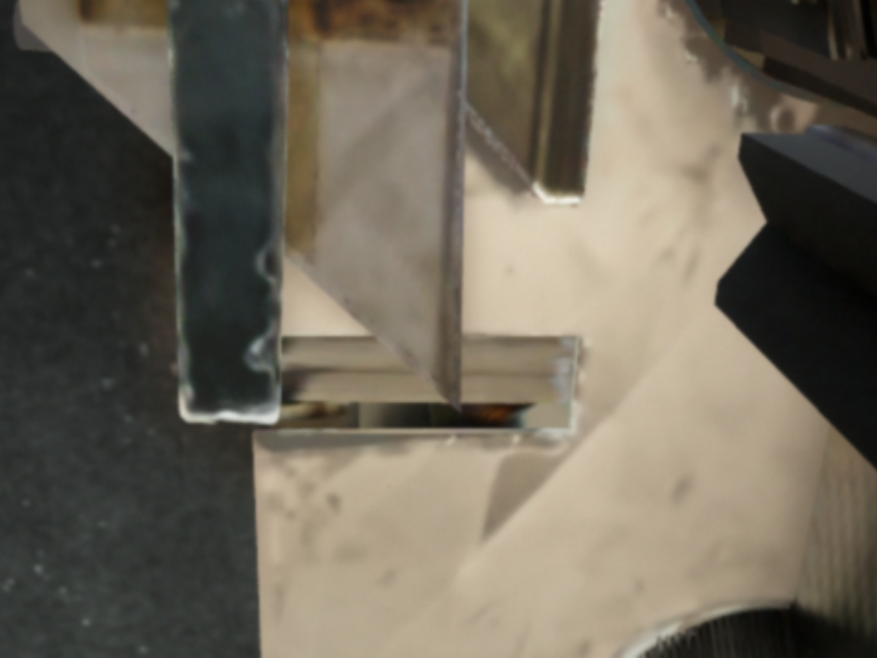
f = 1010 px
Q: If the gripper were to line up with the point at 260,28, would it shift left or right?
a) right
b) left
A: b
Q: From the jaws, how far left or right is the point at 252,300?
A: 0.7 inches left
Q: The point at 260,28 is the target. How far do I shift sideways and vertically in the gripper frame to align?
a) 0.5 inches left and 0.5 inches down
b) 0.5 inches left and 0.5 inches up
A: b
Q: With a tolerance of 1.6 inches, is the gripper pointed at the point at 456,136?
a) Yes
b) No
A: a
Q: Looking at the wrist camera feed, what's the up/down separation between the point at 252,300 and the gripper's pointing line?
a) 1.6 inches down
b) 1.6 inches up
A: a
